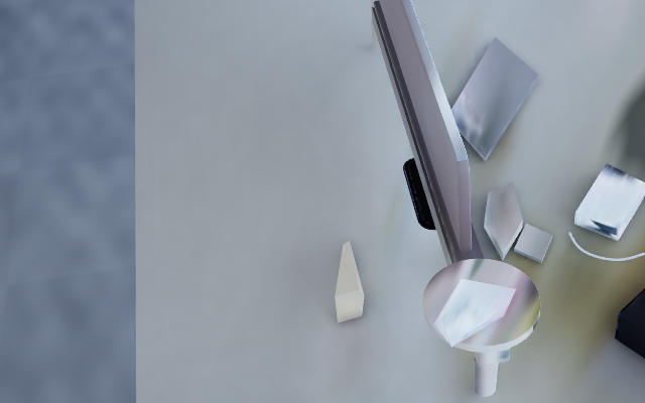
Q1. How far into the scene is the off-white wedge block located at 350,309, counting from the camera in cm? Round it. Number only.
A1. 192

Q2. Which is closer to where the photo was taken from, the white pentagonal block located at 471,300 or the spot at pixel 513,256?
A2. white pentagonal block located at 471,300

Q3. how far apart the shiny white box located at 616,210 and the off-white wedge block located at 350,309
Measure in cm. Round it. Number only.
A3. 54

Q4. the depth at the spot at pixel 518,19 in cm? Round it. Number only.
A4. 257

Q5. Tell me the distance from the camera to the grey pentagonal block located at 500,216. Measure in cm. Round it. Number only.
A5. 206

Q6. Is the spot at pixel 575,51 at a shallower depth than the shiny white box located at 616,210?
A6. No

